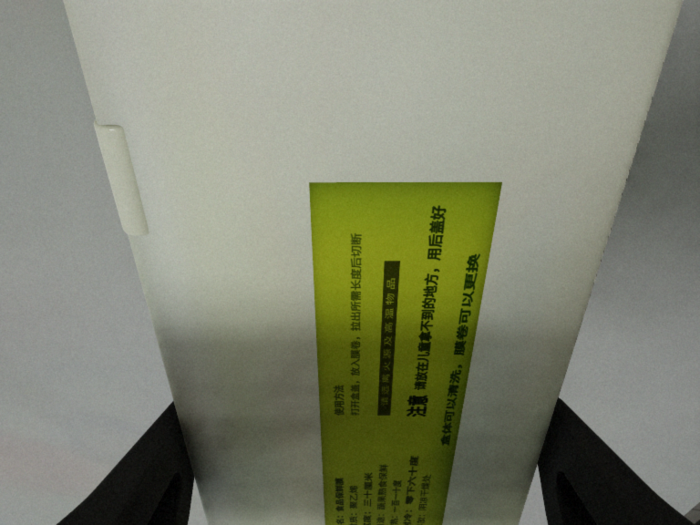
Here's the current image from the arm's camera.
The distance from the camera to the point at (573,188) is 8.4 cm.
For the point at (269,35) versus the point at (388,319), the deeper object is the point at (388,319).
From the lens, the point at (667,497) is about 28.7 cm away.
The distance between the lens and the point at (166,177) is 8.3 cm.
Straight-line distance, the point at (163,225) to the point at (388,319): 4.0 cm.
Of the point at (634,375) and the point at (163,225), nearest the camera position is the point at (163,225).
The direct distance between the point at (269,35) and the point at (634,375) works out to 22.2 cm.
